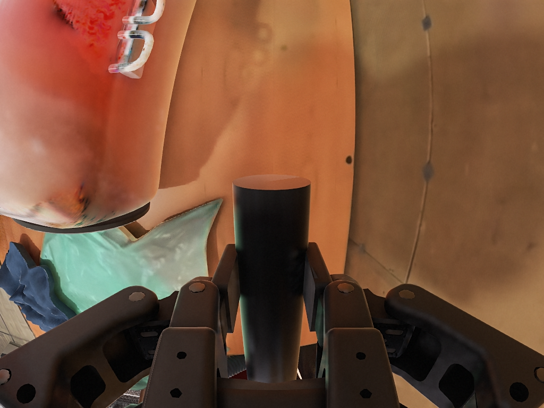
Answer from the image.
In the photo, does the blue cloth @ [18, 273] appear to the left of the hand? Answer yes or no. Yes
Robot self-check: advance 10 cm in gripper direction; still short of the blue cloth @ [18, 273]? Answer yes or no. No
